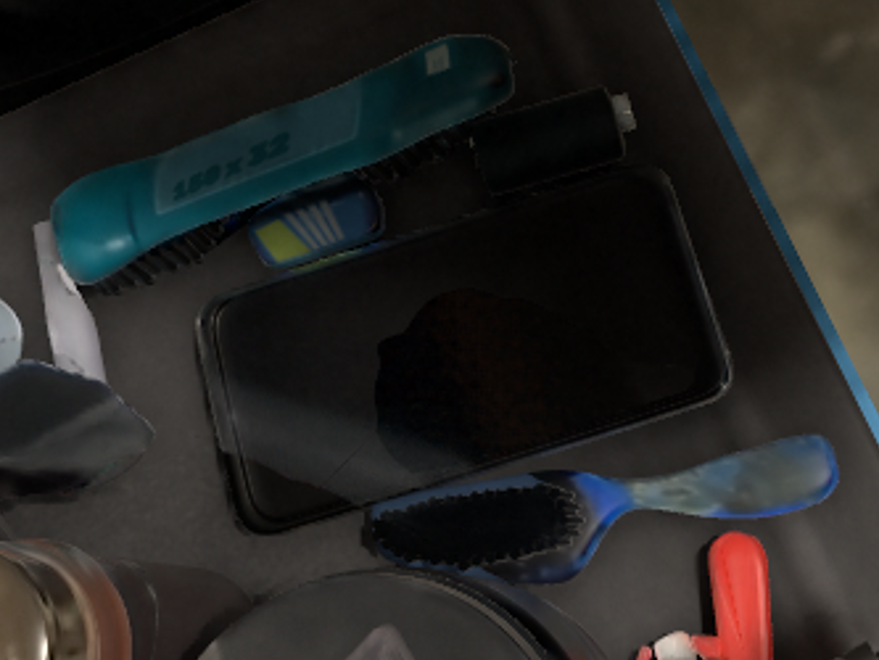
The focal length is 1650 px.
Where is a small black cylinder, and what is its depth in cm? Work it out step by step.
Position in the image: (545, 149)
Opposite edges: (475, 161), (633, 116)
Apparent span = √((633 - 475)² + (161 - 116)²) = 164 px
Physical span ≈ 5.7 cm
Distance from the camera = focal length · physical span / apparent span = 1650 · 5.7 / 164 = 57.3 cm
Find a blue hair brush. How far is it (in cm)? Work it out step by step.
Position in the image: (766, 481)
Opposite edges: (377, 550), (833, 489)
Apparent span = √((833 - 377)² + (550 - 489)²) = 460 px
Physical span ≈ 14.8 cm
Distance from the camera = focal length · physical span / apparent span = 1650 · 14.8 / 460 = 53.1 cm
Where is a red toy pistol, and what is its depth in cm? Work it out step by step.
Position in the image: (735, 621)
Opposite edges: (639, 649), (773, 641)
Apparent span = √((773 - 639)² + (649 - 641)²) = 134 px
Physical span ≈ 4.3 cm
Distance from the camera = focal length · physical span / apparent span = 1650 · 4.3 / 134 = 52.9 cm
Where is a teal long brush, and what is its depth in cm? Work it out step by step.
Position in the image: (135, 225)
Opposite edges: (58, 253), (511, 77)
Apparent span = √((511 - 58)² + (253 - 77)²) = 486 px
Physical span ≈ 16.3 cm
Distance from the camera = focal length · physical span / apparent span = 1650 · 16.3 / 486 = 55.3 cm
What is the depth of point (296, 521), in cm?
54.8
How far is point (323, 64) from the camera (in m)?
0.612
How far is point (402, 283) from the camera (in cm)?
56.9
